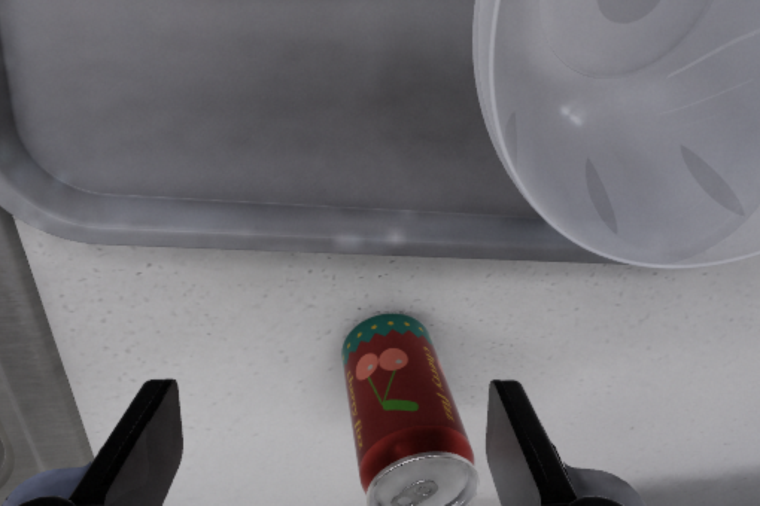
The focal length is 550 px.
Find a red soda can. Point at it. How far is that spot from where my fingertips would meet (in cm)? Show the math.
Where the fingertips would meet: pixel (335, 391), depth ≈ 13.7 cm
Red soda can: pixel (394, 426), depth ≈ 26.0 cm
Forward = object depth - fingertip depth = 26.0 - 13.7 = 12.3 cm
Right of the fingertips ≈ 2.3 cm
Down from the fingertips ≈ 5.8 cm
Total distance = √(forward² + right² + down²) = √(12.3² + 2.3² + 5.8²) = 13.8 cm
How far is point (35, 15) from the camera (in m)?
0.230
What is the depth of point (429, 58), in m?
0.261
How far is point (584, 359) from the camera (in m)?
0.383
